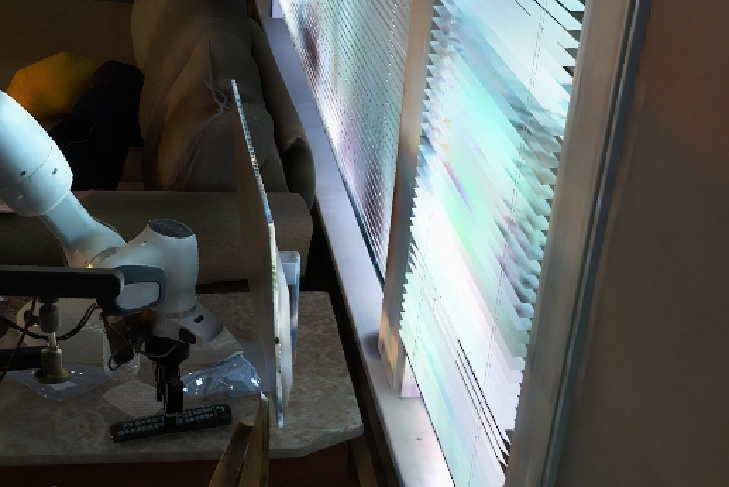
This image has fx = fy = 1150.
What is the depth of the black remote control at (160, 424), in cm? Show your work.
Actual size ≈ 20.9 cm
Endpoints: (110, 433), (232, 412)
Apparent size = √((232 - 110)² + (433 - 412)²) = 124 px
Depth = focal length · actual size / apparent size = 1150 · 20.9 / 124 = 193.8 cm
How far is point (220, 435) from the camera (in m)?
1.943
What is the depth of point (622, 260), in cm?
113.5
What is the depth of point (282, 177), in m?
2.498
